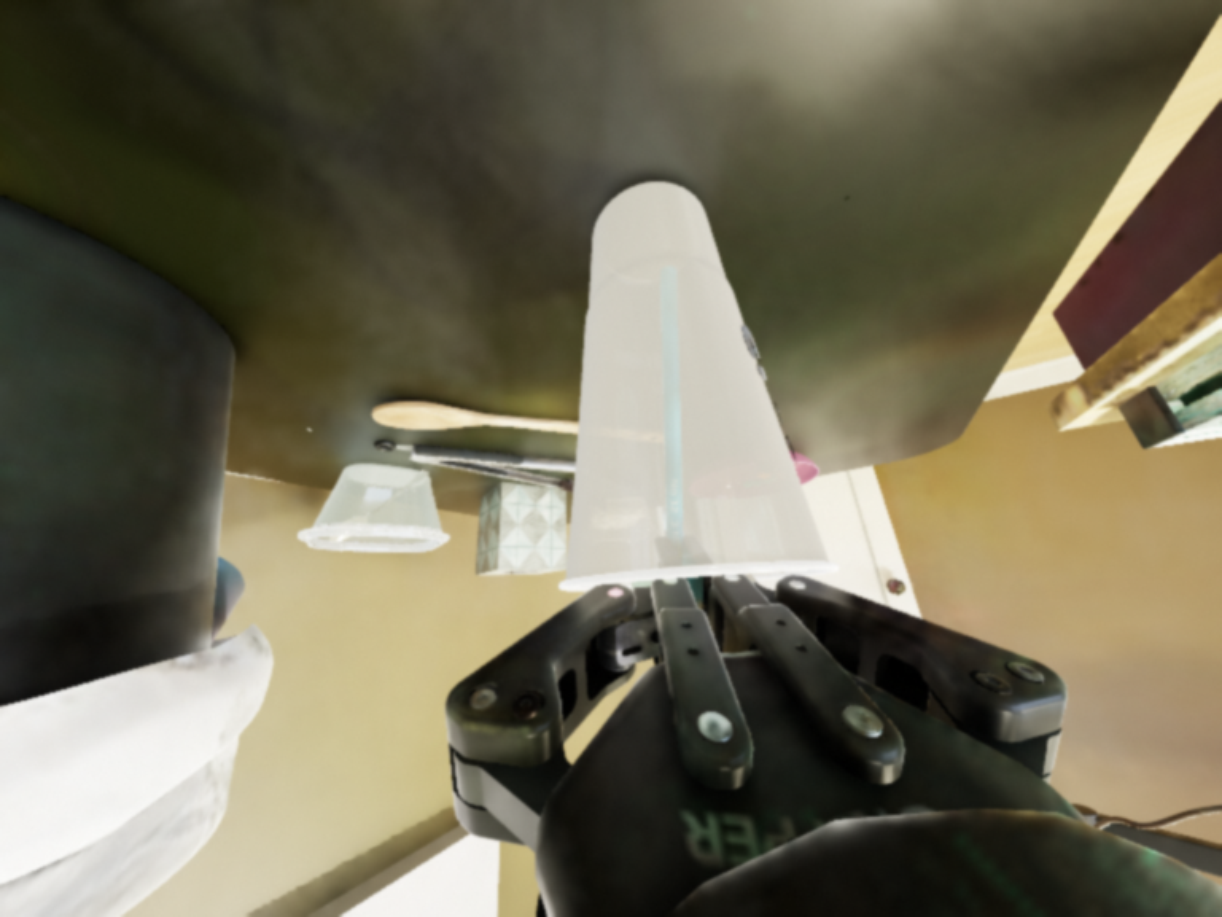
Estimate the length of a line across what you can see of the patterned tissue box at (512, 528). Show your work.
Real size ~ 14.3 cm
Opposite edges: (479, 528), (566, 528)
Size in pixels = 566 - 479 = 87 px
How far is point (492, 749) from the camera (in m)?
0.071
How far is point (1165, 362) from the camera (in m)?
0.249
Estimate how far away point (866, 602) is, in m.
0.106
